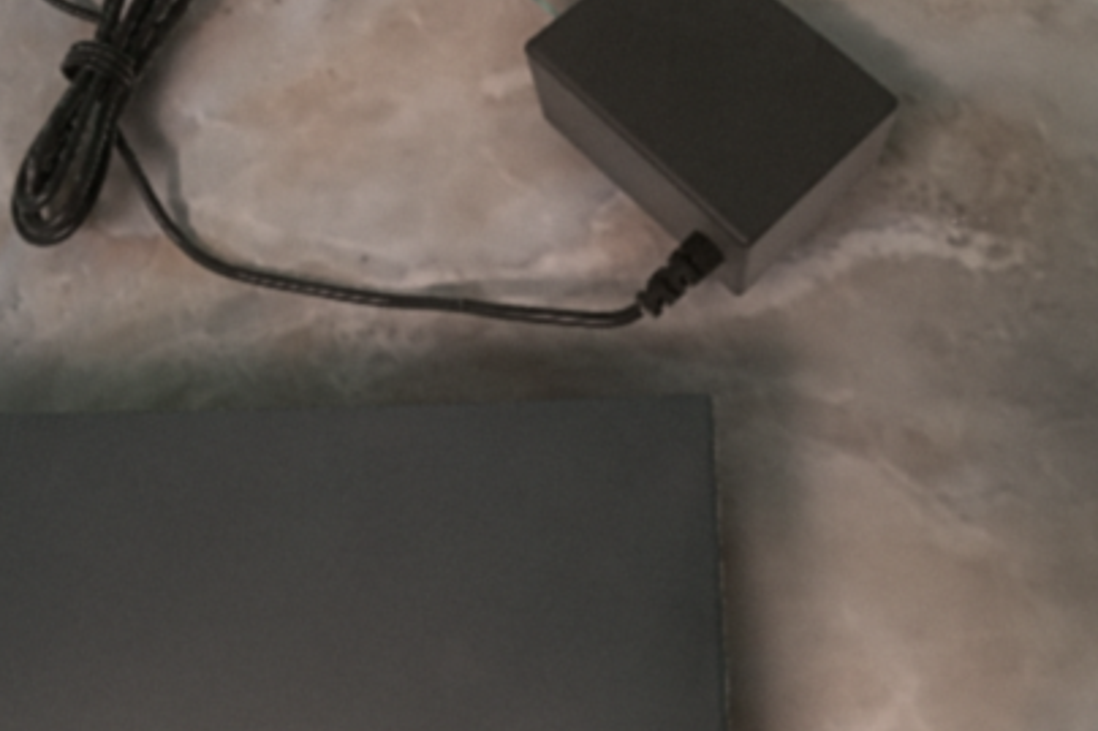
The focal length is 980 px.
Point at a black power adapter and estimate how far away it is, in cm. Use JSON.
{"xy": [688, 150], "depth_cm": 14.0}
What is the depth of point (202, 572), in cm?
12.1
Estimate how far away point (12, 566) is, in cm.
12.0
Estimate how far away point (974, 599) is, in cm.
14.8
